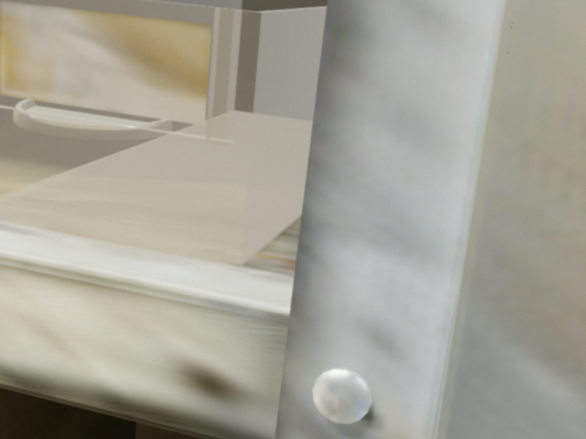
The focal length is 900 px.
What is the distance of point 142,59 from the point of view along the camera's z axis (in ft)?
0.72

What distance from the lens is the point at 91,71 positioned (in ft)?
0.73

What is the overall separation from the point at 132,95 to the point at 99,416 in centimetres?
27.0

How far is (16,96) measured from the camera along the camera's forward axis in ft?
0.76

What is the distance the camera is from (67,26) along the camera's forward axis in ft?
0.73

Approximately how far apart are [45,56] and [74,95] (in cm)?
1.2

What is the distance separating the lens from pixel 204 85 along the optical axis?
8.50 inches

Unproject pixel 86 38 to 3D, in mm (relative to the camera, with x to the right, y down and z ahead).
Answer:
(-52, -45, 222)

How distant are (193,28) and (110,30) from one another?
22 mm

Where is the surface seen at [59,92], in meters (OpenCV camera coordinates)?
(-0.060, -0.033, 0.228)

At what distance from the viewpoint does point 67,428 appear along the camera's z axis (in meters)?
0.42

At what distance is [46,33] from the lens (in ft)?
0.74

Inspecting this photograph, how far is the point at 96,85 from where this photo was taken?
0.22m

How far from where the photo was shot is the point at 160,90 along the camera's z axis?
219 millimetres

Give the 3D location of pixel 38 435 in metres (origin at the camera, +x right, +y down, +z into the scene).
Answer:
(-0.113, 0.095, 0.395)

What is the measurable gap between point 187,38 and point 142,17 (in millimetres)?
13
